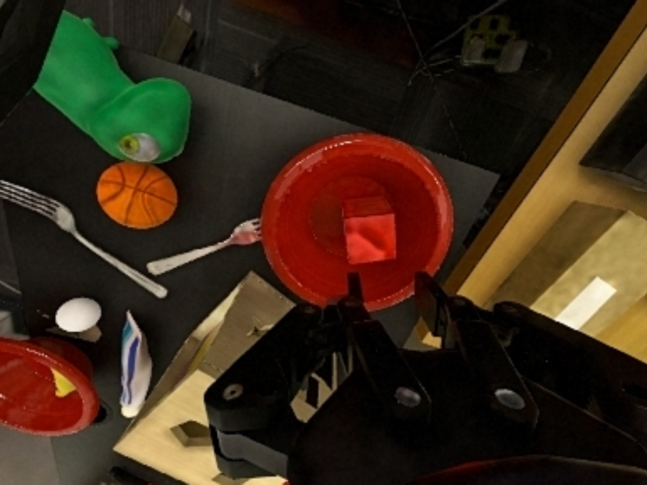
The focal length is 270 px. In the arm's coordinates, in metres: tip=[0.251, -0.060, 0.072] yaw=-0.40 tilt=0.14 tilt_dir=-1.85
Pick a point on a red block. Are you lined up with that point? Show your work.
Red block: pixel (373, 236)
Spot straight below the gripper: (368, 233)
Gap right in the image ≈ 0.004 m
Gap up in the image ≈ -0.003 m
Image right, in the arm's axes = (cos(yaw), sin(yaw)) = (cos(-0.40), sin(-0.40)) = (0.921, -0.389)
Image up, in the arm's axes = (-sin(yaw), cos(yaw)) = (0.389, 0.921)
Move = gap right × image right + gap up × image up = 0.004 × (0.921, -0.389) + (-0.003) × (0.389, 0.921) = (0.003, -0.004) m
Target = tip + move = (0.251, -0.060) + (0.003, -0.004) = (0.254, -0.064) m
Distance to move = √(0.003² + (-0.004)²) = 0.005 m
Lined up (within 0.02 m)? 0.005 < 0.02, so yes
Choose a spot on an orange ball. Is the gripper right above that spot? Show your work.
Orange ball: pixel (139, 184)
Spot straight below the gripper: (368, 233)
Gap right in the image ≈ -0.197 m
Gap up in the image ≈ 0.052 m
Image right, in the arm's axes = (cos(yaw), sin(yaw)) = (cos(-0.40), sin(-0.40)) = (0.921, -0.389)
Image up, in the arm's axes = (-sin(yaw), cos(yaw)) = (0.389, 0.921)
Move = gap right × image right + gap up × image up = -0.197 × (0.921, -0.389) + 0.052 × (0.389, 0.921) = (-0.161, 0.125) m
Target = tip + move = (0.251, -0.060) + (-0.161, 0.125) = (0.090, 0.065) m
Distance to move = √((-0.161)² + 0.125²) = 0.204 m
Lined up (within 0.02 m)? 0.204 ≥ 0.02, so no
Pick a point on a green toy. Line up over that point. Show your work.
Green toy: pixel (88, 90)
Spot straight below the gripper: (368, 233)
Gap right in the image ≈ -0.210 m
Gap up in the image ≈ 0.123 m
Image right, in the arm's axes = (cos(yaw), sin(yaw)) = (cos(-0.40), sin(-0.40)) = (0.921, -0.389)
Image up, in the arm's axes = (-sin(yaw), cos(yaw)) = (0.389, 0.921)
Move = gap right × image right + gap up × image up = -0.210 × (0.921, -0.389) + 0.123 × (0.389, 0.921) = (-0.146, 0.195) m
Target = tip + move = (0.251, -0.060) + (-0.146, 0.195) = (0.105, 0.135) m
Distance to move = √((-0.146)² + 0.195²) = 0.244 m
Lined up to begin with (within 0.02 m)? 0.244 ≥ 0.02, so no
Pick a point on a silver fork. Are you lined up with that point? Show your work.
Silver fork: pixel (157, 266)
Spot straight below the gripper: (368, 233)
Gap right in the image ≈ -0.243 m
Gap up in the image ≈ -0.055 m
Image right, in the arm's axes = (cos(yaw), sin(yaw)) = (cos(-0.40), sin(-0.40)) = (0.921, -0.389)
Image up, in the arm's axes = (-sin(yaw), cos(yaw)) = (0.389, 0.921)
Move = gap right × image right + gap up × image up = -0.243 × (0.921, -0.389) + (-0.055) × (0.389, 0.921) = (-0.245, 0.044) m
Target = tip + move = (0.251, -0.060) + (-0.245, 0.044) = (0.006, -0.016) m
Distance to move = √((-0.245)² + 0.044²) = 0.249 m
Lined up (within 0.02 m)? 0.249 ≥ 0.02, so no
